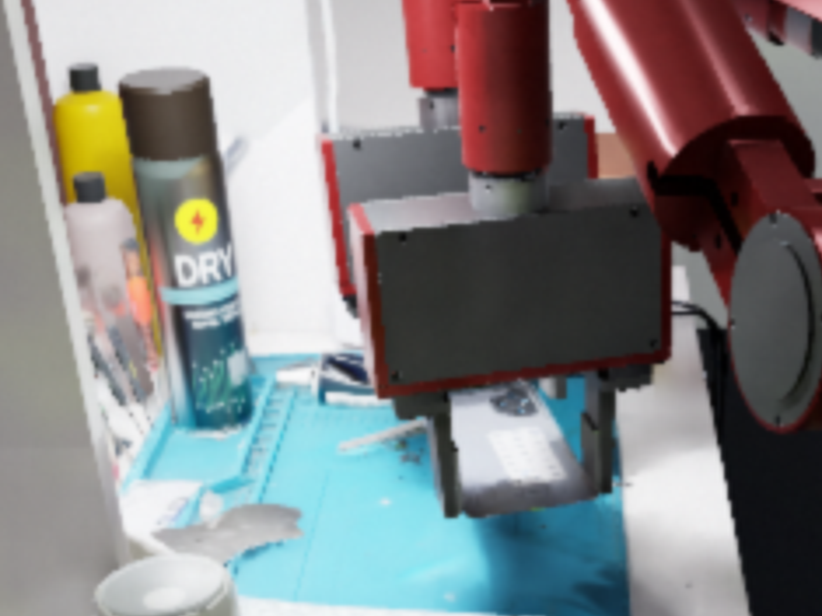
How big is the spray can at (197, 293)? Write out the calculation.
Physical span ≈ 17.7 cm
Endpoints: (176, 161), (221, 433)
Span in the image = √((221 - 176)² + (433 - 161)²) = 276 px
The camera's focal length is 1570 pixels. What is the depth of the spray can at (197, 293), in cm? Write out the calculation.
Depth = focal length · physical span / span in the image = 1570 · 17.7 / 276 = 100.7 cm
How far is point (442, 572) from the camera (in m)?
0.866
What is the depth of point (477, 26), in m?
0.688
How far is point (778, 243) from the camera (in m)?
0.530
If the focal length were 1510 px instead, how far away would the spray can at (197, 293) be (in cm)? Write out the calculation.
Depth = focal length · physical span / span in the image = 1510 · 17.7 / 276 = 96.8 cm
